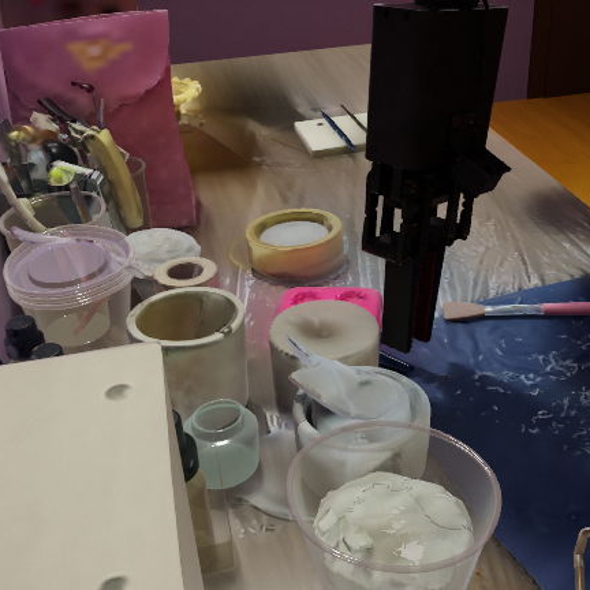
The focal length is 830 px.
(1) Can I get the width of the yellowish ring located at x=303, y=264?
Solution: 3.5 in
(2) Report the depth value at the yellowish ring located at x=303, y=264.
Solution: 29.1 in
